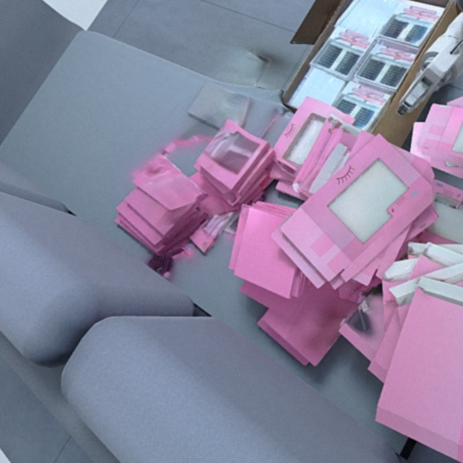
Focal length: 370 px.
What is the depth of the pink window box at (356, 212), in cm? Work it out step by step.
Real size ≈ 30.4 cm
Edge pixels: (307, 259), (410, 163)
Size in pixels = sqrt((410 - 307)^2 + (259 - 163)^2) = 141 px
Distance from the camera = focal length * real size / size in pixels = 370 * 30.4 / 141 = 79.8 cm
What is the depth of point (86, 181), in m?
1.34
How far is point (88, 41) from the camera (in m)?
1.56
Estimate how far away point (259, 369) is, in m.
0.79
